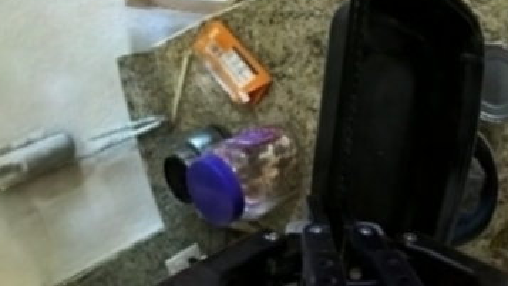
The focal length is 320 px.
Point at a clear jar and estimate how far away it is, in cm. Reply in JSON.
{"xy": [272, 155], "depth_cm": 49.8}
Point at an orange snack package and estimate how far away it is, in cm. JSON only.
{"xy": [232, 56], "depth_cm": 55.9}
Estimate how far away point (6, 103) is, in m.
0.502
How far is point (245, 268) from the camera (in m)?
0.102
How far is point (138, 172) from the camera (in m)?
0.763
